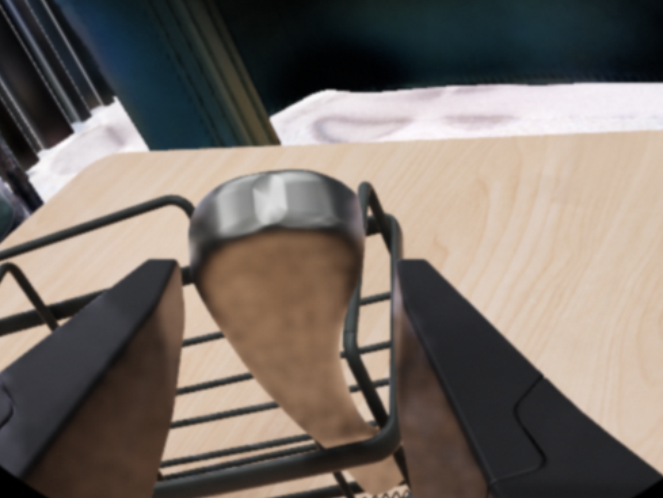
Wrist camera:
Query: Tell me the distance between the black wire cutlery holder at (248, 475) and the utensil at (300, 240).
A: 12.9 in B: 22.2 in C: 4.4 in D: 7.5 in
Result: C: 4.4 in
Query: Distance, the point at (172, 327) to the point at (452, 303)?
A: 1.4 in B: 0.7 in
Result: A: 1.4 in
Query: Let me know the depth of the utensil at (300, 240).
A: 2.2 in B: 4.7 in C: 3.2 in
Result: C: 3.2 in
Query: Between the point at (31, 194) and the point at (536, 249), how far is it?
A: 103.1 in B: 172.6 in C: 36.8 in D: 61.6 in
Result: C: 36.8 in
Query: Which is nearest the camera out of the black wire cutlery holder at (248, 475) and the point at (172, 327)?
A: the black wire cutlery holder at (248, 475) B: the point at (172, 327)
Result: B: the point at (172, 327)
